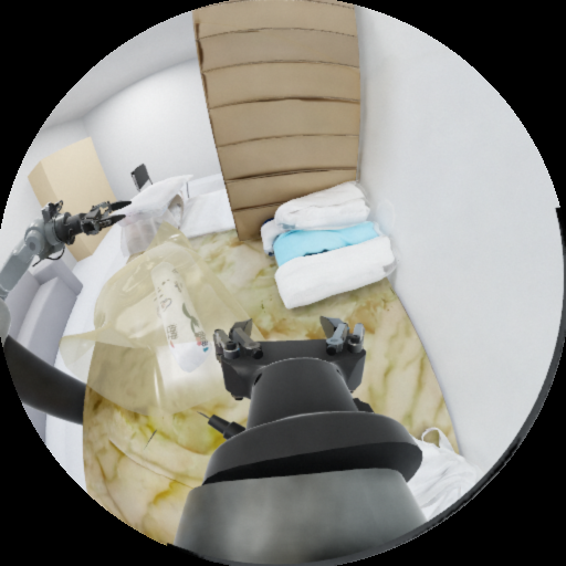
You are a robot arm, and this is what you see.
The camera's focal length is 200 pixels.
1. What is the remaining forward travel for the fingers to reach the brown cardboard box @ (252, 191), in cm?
21.3
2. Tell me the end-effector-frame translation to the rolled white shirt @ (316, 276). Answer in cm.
5.7 right; 4.1 up; 10.5 forward
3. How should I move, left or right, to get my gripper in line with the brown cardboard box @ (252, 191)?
left
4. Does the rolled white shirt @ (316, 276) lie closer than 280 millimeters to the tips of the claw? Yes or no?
yes
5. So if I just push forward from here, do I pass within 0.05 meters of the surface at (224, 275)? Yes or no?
no
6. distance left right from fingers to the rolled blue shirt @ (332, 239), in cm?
10.4 right
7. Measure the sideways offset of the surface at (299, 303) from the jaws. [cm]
2.8 right
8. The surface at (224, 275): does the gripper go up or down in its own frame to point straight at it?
up
